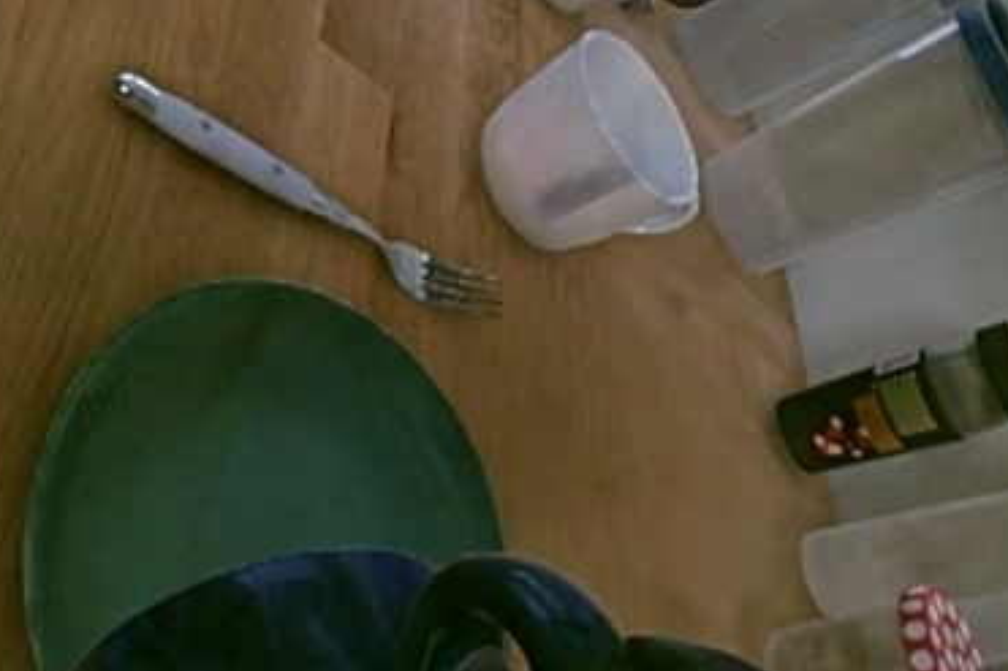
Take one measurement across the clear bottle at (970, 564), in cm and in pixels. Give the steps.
Real span ≈ 5.9 cm
Edge pixels: (960, 500), (976, 602)
Apparent span = √((976 − 960)² + (602 − 500)²) = 103 px
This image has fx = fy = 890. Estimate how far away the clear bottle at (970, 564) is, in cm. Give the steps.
Depth = focal length × real span / apparent span = 890 × 5.9 / 103 = 51.0 cm
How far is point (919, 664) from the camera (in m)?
0.436
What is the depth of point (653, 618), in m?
0.448
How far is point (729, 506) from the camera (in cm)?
54.9
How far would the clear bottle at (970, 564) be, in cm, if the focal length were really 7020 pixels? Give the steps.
Depth = focal length × real span / apparent span = 7020 × 5.9 / 103 = 402.1 cm
